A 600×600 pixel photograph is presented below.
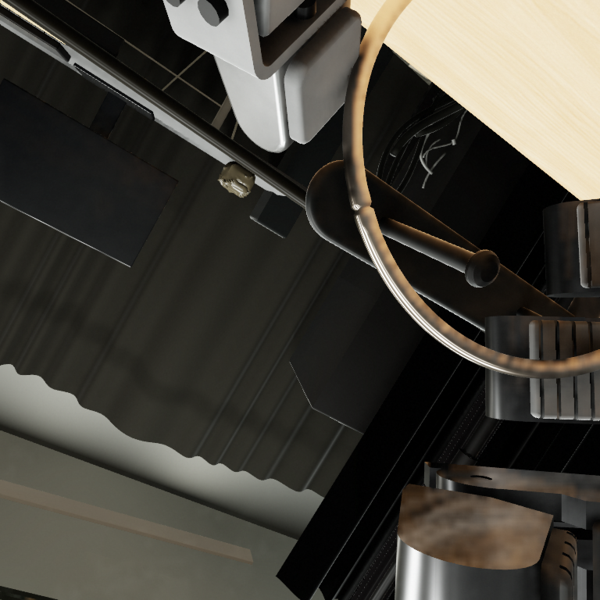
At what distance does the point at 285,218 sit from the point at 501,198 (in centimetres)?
78.2

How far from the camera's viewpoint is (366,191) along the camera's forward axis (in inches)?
3.58

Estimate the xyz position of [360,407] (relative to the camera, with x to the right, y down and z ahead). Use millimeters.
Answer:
(208, 369, 1669)

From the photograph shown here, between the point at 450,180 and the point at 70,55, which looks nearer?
the point at 70,55

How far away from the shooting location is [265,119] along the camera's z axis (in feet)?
0.299

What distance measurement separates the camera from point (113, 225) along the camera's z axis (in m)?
1.574

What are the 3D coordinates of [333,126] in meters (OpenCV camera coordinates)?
(0.129, -0.661, 1.850)

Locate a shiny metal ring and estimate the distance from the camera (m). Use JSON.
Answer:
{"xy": [349, 132], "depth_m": 0.090}

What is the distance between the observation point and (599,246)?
0.376ft

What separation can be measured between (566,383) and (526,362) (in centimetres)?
1.3

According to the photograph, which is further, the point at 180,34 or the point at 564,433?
the point at 564,433

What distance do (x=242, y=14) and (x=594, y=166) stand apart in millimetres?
489

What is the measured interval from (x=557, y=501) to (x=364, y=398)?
164.2 cm

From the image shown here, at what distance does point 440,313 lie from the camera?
5.176 ft

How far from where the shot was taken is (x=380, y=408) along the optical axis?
63.22 inches

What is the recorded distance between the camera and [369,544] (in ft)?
5.606

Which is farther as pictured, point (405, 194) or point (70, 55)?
point (405, 194)

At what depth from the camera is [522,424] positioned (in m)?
1.548
